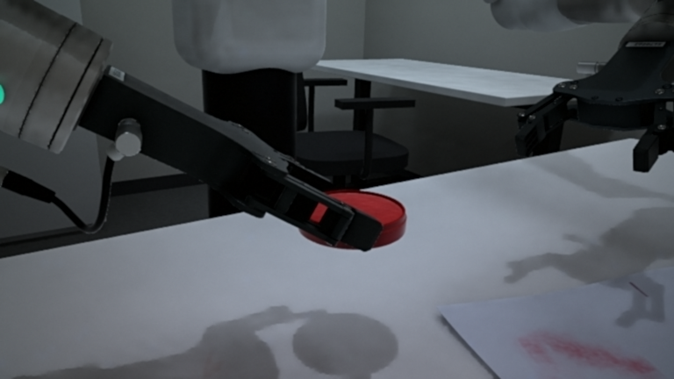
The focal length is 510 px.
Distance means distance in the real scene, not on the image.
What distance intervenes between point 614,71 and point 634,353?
210 mm

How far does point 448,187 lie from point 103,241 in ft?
1.30

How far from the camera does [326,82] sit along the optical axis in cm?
217.3

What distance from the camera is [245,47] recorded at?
0.62 m

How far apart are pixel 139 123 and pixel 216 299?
0.18m

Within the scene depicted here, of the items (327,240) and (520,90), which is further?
(520,90)

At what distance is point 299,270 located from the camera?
1.372 ft

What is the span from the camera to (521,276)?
0.42m

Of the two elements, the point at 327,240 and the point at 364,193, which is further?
the point at 364,193

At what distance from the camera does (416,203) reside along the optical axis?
0.58m

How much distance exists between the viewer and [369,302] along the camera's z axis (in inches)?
14.74

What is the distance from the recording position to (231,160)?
0.24 metres

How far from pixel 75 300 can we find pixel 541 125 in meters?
0.36

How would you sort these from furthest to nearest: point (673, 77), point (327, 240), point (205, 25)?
1. point (205, 25)
2. point (673, 77)
3. point (327, 240)

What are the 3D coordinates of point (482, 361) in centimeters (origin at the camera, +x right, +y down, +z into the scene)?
(8.8, 10.5, 31.2)

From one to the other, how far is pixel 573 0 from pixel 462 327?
457mm

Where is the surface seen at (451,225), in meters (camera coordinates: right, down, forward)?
(0.117, 0.036, 0.522)

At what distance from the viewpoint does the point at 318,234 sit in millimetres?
244

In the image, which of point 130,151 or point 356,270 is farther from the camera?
point 356,270

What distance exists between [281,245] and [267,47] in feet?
0.93

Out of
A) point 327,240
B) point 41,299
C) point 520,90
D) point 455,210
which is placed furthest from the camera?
point 520,90

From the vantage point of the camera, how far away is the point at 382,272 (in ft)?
1.38

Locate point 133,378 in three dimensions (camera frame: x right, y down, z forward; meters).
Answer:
(-0.115, 0.107, 0.289)
